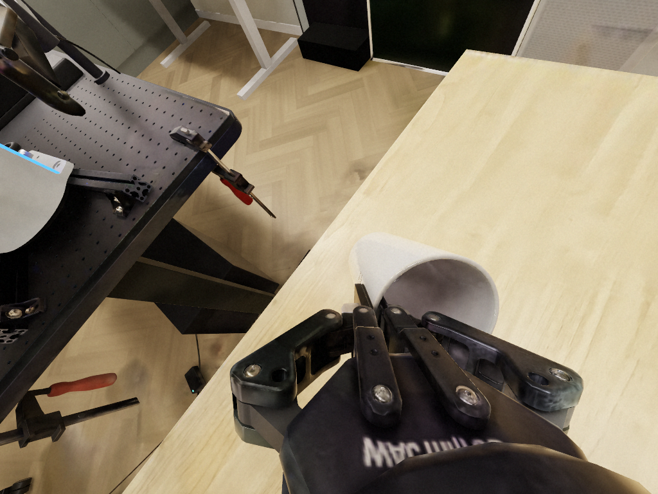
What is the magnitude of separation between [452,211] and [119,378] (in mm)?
1637

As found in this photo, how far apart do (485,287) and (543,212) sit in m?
0.225

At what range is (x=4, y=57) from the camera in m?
0.200

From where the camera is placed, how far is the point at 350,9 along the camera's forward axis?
54.85 inches

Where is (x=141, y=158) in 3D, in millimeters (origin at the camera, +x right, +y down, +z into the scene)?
(-329, -155, 394)

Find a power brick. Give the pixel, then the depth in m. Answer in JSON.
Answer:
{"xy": [195, 378], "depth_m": 0.999}

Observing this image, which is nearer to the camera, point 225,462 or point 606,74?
point 225,462

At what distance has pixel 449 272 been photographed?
180 millimetres

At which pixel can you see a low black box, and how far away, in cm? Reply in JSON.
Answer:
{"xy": [331, 41], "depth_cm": 147.1}

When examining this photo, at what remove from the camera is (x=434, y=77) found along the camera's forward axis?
1.295 m

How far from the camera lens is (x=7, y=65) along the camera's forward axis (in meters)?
0.208

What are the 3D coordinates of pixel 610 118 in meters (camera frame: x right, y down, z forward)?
(0.374, -0.170, 0.299)

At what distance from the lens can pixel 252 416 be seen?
7.7 cm

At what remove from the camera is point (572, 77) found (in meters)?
0.334

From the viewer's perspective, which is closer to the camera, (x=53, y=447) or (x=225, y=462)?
(x=225, y=462)

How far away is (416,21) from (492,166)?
1.376 metres

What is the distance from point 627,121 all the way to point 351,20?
1748 mm

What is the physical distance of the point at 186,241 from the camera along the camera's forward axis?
0.793 meters

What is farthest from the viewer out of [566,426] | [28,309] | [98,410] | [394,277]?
[98,410]
